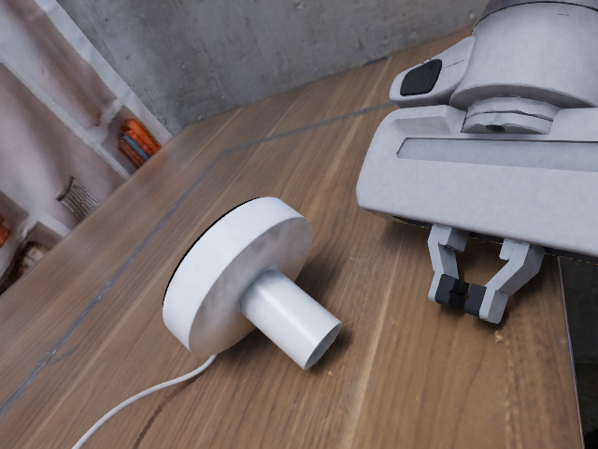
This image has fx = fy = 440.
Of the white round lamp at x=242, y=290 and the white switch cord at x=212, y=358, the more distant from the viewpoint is the white switch cord.
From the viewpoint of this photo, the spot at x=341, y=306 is 330 millimeters away.
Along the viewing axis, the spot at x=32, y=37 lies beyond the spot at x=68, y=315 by 283 millimeters.
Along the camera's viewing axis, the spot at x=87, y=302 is 522 millimeters out.
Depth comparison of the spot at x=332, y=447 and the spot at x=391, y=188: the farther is the spot at x=391, y=188.
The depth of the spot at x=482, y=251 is 313 millimeters.
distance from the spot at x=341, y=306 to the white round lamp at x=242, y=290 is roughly 84 millimeters
